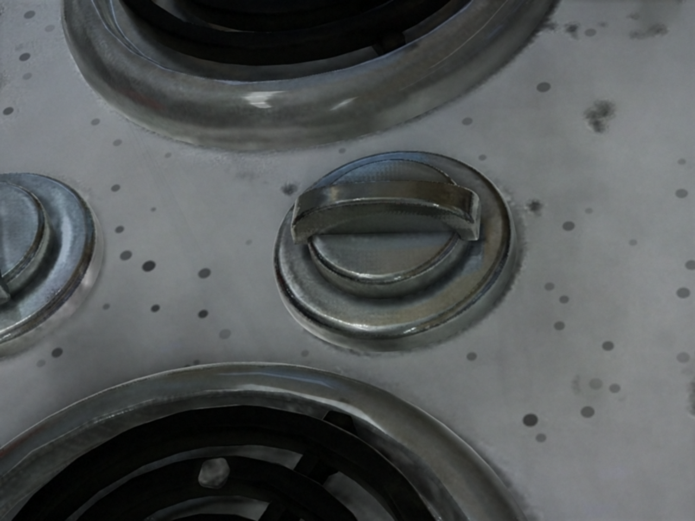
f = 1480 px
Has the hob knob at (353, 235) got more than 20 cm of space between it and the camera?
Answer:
yes
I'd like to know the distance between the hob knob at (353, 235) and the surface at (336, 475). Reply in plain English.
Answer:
Close to 5.6 cm.
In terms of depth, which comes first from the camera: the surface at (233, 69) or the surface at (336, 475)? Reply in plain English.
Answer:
the surface at (336, 475)
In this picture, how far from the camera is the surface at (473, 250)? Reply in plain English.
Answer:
Depth: 31.3 cm.
